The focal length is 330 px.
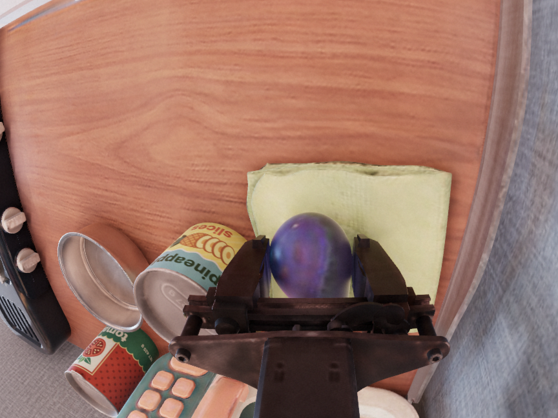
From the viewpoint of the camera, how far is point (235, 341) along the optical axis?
10.5 cm

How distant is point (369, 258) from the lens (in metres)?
0.138

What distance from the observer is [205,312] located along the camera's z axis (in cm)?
12.3

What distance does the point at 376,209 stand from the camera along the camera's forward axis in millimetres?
164

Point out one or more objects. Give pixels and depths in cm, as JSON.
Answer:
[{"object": "purple egg-shaped toy", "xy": [318, 271], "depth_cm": 14.2}, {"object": "saucepan", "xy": [101, 282], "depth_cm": 28.0}]

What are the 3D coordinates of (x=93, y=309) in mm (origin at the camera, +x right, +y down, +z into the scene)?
(-173, 91, 263)

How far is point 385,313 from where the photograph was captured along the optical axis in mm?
106

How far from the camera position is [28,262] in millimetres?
280

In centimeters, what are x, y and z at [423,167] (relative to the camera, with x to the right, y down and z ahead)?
(7.3, -2.1, 15.4)

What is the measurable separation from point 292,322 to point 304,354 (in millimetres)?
30

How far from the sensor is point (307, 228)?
0.145 meters

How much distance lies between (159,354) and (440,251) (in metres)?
0.285

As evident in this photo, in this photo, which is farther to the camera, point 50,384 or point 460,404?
point 50,384

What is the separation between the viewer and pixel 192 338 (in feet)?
0.355

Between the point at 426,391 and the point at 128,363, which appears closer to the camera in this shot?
the point at 426,391

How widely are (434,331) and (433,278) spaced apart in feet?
0.235

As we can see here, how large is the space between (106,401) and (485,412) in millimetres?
309

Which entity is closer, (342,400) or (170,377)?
(342,400)
